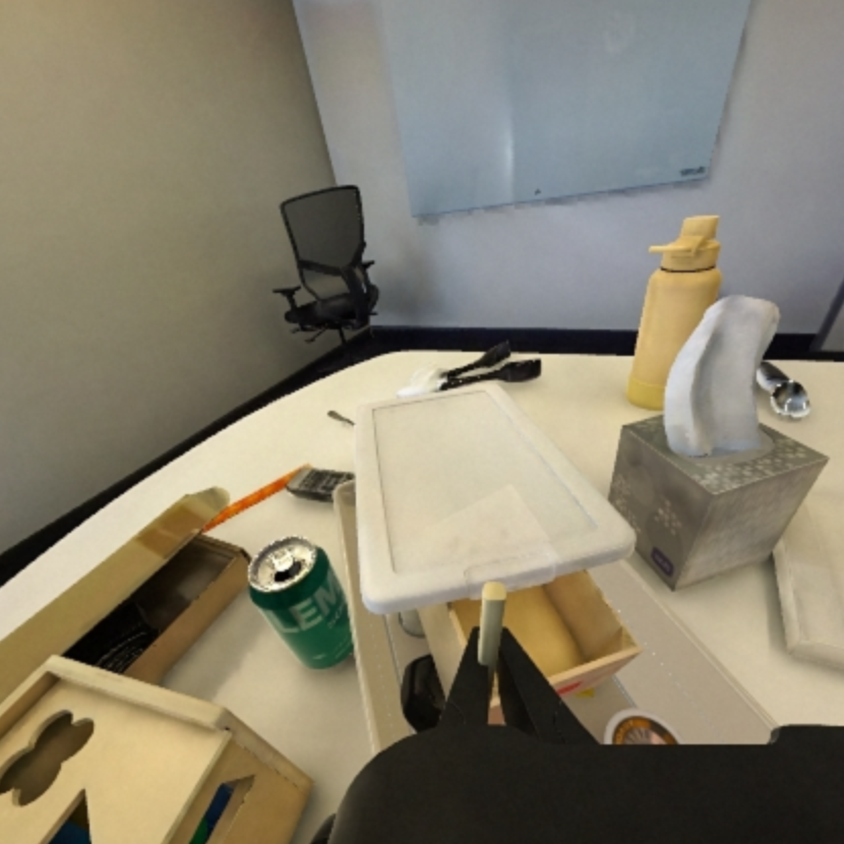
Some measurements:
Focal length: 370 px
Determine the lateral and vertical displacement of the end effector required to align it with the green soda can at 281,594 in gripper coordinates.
Go 5 inches to the left and 3 inches down.

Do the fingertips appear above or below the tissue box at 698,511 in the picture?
The fingertips appear below the tissue box at 698,511 in the picture.

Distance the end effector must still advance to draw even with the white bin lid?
8 inches in the pointing direction.

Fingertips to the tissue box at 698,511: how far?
Distance is 10 inches.

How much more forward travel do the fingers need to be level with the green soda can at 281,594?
Around 5 inches to go.

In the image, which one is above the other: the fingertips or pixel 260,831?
In the image, the fingertips are above pixel 260,831.

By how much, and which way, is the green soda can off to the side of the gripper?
My estimate is 5 inches to the left.

